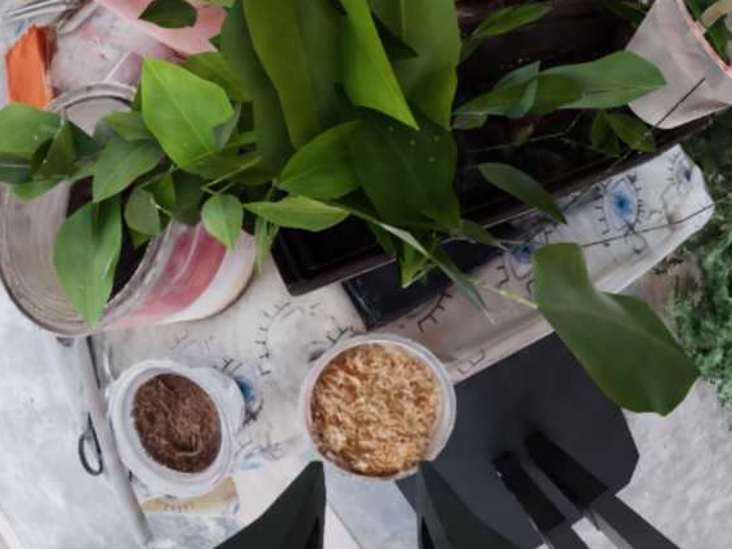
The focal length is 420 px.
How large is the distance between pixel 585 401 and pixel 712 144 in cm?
76.6

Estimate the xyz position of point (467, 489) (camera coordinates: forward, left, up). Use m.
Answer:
(0.933, -0.254, -0.541)

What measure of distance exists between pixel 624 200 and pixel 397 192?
369mm

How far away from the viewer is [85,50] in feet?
1.374

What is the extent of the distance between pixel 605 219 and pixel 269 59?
40.4cm

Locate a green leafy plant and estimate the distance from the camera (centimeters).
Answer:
(312, 54), 13.7 centimeters

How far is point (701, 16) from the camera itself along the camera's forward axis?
0.138m

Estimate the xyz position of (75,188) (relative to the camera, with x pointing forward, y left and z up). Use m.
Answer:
(0.305, 0.261, 0.076)

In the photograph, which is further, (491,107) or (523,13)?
(523,13)

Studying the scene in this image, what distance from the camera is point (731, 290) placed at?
37.00 inches

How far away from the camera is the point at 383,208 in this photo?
0.158 metres

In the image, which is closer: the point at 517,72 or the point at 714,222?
the point at 517,72

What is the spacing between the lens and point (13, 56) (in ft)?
1.326

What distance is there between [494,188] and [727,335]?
111.2cm

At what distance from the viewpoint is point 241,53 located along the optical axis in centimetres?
12.6

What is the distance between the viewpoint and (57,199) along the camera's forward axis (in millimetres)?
291

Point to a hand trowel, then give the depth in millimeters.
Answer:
[124,490], 247 millimeters

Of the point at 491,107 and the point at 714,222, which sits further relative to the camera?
the point at 714,222

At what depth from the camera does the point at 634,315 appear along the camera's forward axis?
18.6cm
